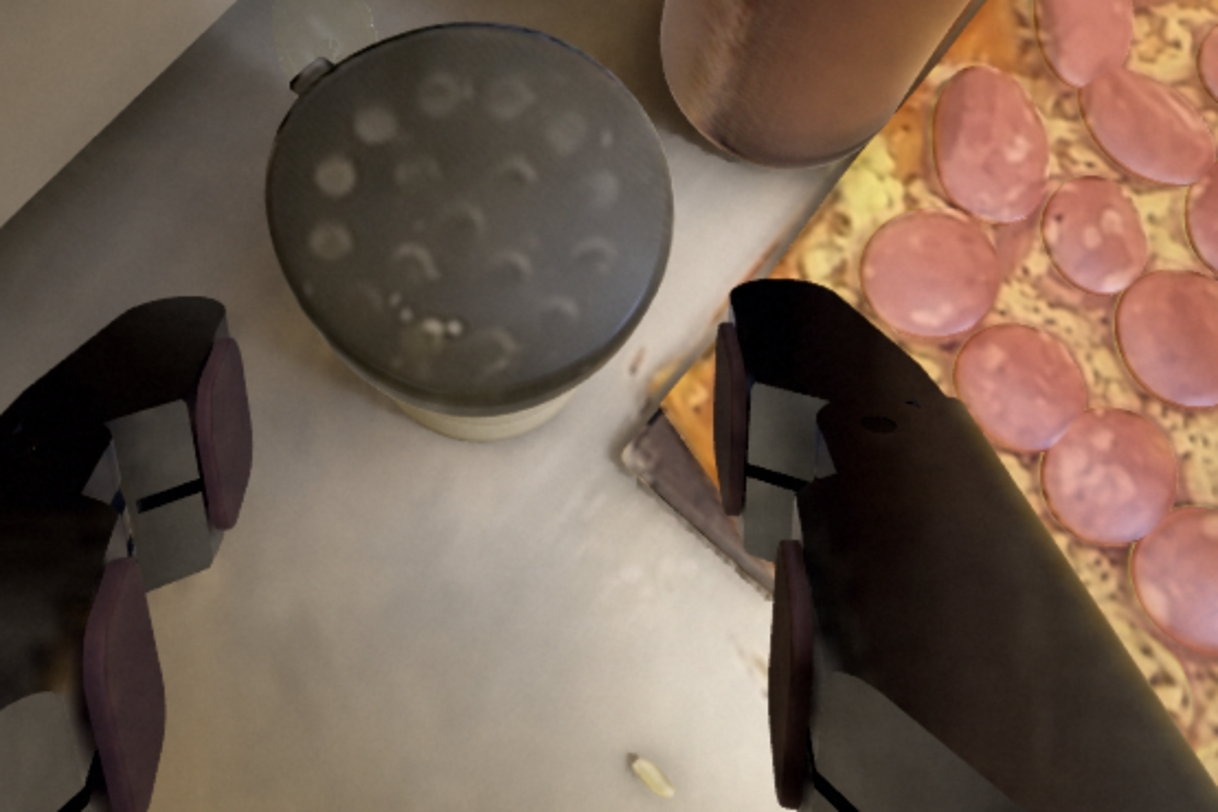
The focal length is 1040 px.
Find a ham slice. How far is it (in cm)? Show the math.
Location: (938, 290)
Opposite edges: (858, 273), (997, 273)
Apparent size = 997 - 858 = 139 px
Physical size ≈ 3.7 cm
Depth = focal length * physical size / apparent size = 1040 * 3.7 / 139 = 27.7 cm
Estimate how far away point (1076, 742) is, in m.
0.095
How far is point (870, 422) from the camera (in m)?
0.151
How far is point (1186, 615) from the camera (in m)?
0.255
